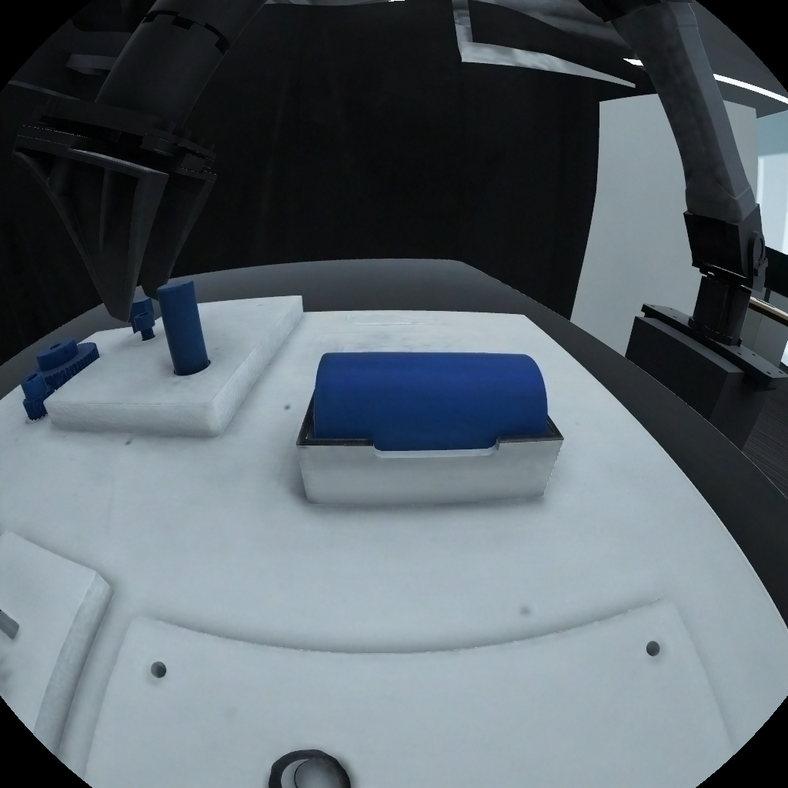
Q1. What gripper opening do I need for the large blue cylinder at 395,417?
A1. About 2.6 cm

Q2. Looking at this photo, is the small blue gear at 36,407 or the large blue cylinder at 395,417 farther from where the picture was taken?
A2. The small blue gear

Q3. How long does the large blue cylinder at 395,417 measure from end to end?
A3. About 5.7 cm

